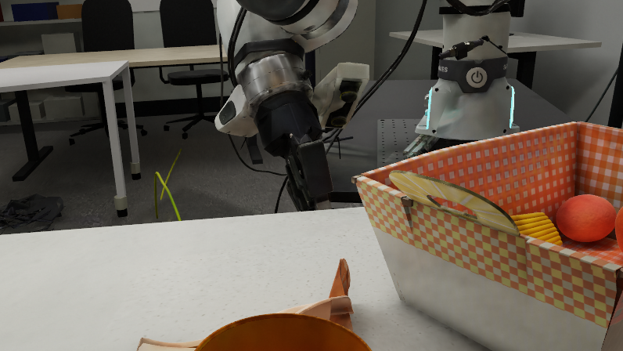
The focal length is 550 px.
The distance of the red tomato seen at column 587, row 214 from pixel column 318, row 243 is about 9.0 in.
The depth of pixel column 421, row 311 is 16.2 in.
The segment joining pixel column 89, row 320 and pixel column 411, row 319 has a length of 9.3 in.
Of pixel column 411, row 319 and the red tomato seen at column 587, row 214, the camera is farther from the red tomato seen at column 587, row 214.
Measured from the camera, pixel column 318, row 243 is 20.6 in away.
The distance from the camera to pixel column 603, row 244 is 19.9 in.
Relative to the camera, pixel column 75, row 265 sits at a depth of 18.9 in.
